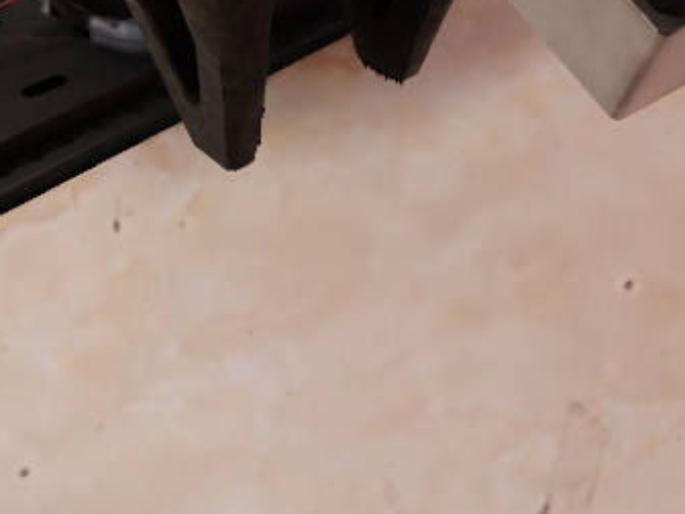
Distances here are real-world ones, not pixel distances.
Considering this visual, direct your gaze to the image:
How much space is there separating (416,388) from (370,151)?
97 mm

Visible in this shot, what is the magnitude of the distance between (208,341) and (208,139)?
16.2 centimetres

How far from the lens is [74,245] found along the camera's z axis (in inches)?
19.42

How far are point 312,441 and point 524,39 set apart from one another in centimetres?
18.8

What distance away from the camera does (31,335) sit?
469mm

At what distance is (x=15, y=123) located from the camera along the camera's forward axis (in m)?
0.513

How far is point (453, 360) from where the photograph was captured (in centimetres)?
46.6

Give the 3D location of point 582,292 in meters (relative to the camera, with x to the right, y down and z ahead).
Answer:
(0.070, 0.010, 0.485)

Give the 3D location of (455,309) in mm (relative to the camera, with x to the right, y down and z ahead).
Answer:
(33, 15, 479)

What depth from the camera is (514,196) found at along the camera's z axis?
20.17 inches

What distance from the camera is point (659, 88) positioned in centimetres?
22.1

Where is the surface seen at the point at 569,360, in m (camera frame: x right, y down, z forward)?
(0.064, 0.029, 0.467)

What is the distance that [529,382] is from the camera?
0.461 metres

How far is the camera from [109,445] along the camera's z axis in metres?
0.443

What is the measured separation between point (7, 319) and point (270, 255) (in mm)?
79

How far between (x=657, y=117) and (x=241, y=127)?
0.881 ft

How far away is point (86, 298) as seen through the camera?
0.479 m
